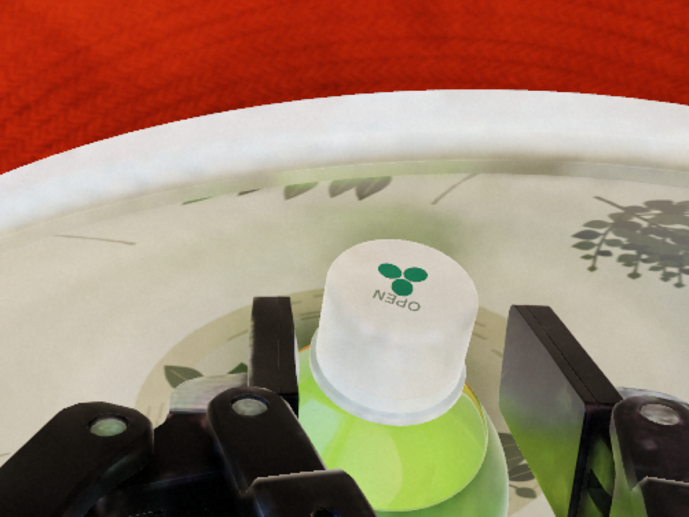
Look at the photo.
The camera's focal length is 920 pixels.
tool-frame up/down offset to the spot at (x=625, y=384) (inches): down by 1.6
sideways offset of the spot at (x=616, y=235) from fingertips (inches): right by 2.1
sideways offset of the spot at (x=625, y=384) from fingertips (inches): right by 2.9
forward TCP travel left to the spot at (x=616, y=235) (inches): 1.3
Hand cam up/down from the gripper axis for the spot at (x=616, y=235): up
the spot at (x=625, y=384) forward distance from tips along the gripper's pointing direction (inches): 2.5
